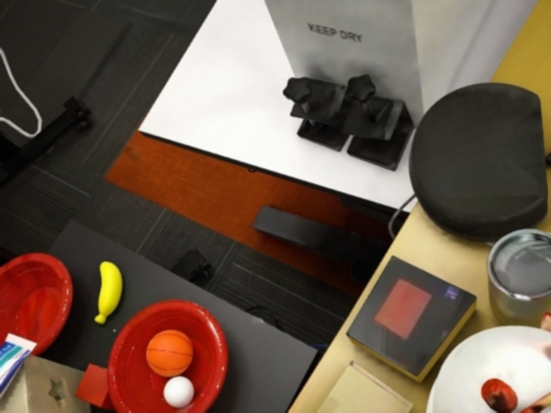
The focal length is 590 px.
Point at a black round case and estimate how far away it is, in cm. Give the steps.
Position in the image: (461, 168)
Edges: (409, 169), (544, 158)
Apparent size = sqrt((544 - 409)^2 + (169 - 158)^2) = 135 px
Physical size: about 16.3 cm
Depth = focal length * physical size / apparent size = 590 * 16.3 / 135 = 71.2 cm
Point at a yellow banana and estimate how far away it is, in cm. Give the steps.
Position in the image: (106, 298)
Edges: (107, 315), (112, 263)
Apparent size = sqrt((112 - 107)^2 + (315 - 263)^2) = 52 px
Physical size: about 8.1 cm
Depth = focal length * physical size / apparent size = 590 * 8.1 / 52 = 91.9 cm
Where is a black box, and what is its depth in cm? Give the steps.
Position in the image: (401, 304)
Edges: (386, 362), (436, 277)
Apparent size = sqrt((436 - 386)^2 + (362 - 277)^2) = 99 px
Physical size: about 11.7 cm
Depth = focal length * physical size / apparent size = 590 * 11.7 / 99 = 69.7 cm
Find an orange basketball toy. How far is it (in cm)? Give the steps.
Position in the image: (176, 347)
Edges: (146, 353), (192, 353)
Apparent size = 192 - 146 = 46 px
Physical size: about 6.2 cm
Depth = focal length * physical size / apparent size = 590 * 6.2 / 46 = 79.5 cm
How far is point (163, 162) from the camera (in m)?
1.970
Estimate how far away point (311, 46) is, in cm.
92.3
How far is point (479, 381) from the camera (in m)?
0.505
